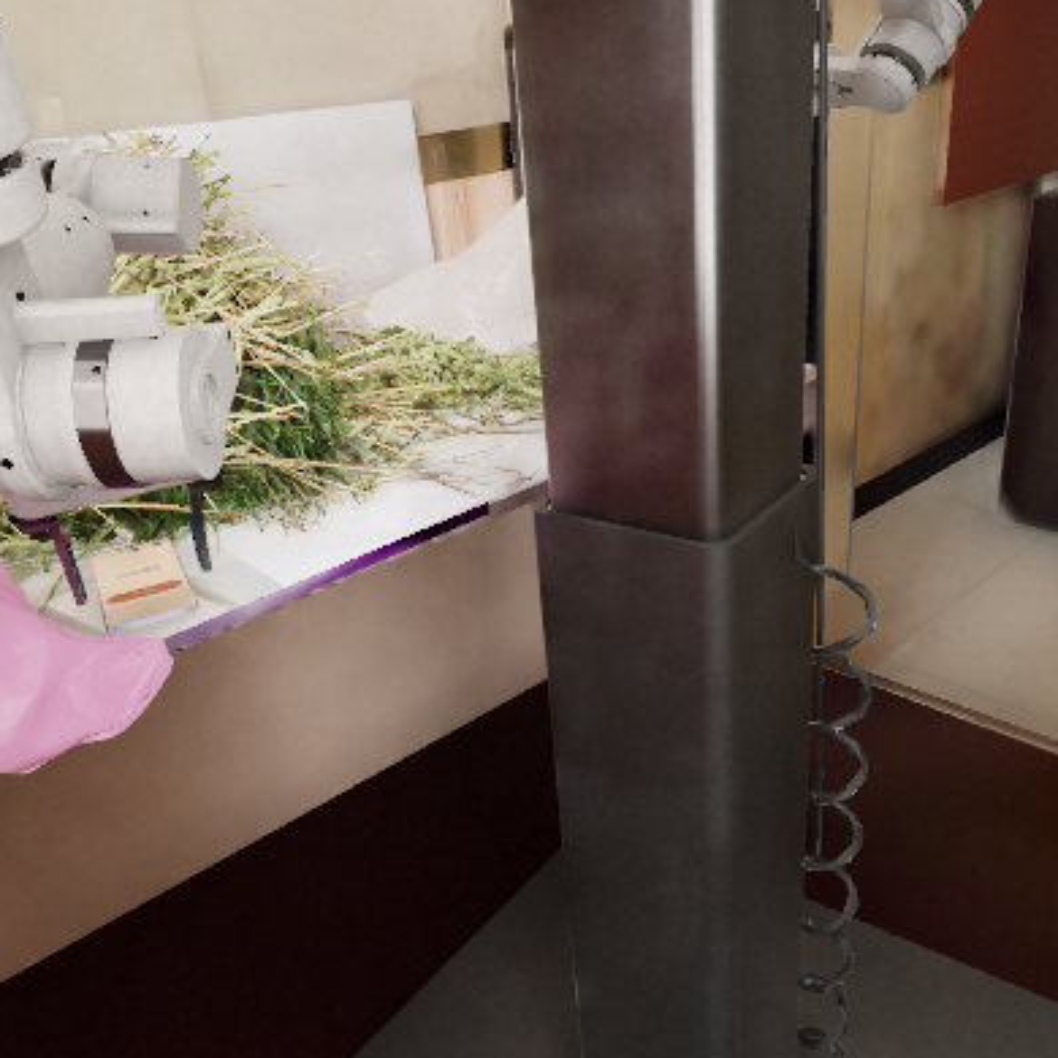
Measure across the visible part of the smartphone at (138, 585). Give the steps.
Actual span ≈ 7.6 cm
Endpoints: (98, 596), (186, 572)
Span in pixels = √((186 - 98)² + (596 - 572)²) = 91 px
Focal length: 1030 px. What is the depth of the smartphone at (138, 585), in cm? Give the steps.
Distance from the camera = focal length × actual span / span in pixels = 1030 × 7.6 / 91 = 86.0 cm
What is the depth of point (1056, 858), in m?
1.495
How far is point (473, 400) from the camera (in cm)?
131.3
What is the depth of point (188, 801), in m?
1.617
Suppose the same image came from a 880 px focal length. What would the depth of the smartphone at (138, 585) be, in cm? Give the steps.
Distance from the camera = focal length × actual span / span in pixels = 880 × 7.6 / 91 = 73.5 cm
